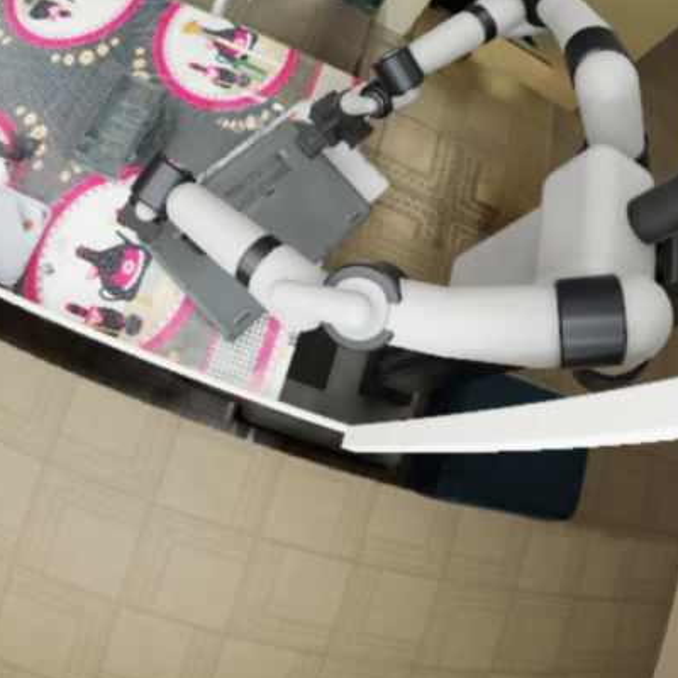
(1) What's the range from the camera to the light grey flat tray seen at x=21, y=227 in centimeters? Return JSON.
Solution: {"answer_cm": 79.2}
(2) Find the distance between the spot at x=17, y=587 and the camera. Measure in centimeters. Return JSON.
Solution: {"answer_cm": 129.8}
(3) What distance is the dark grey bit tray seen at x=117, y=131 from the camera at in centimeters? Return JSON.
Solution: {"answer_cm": 83.8}
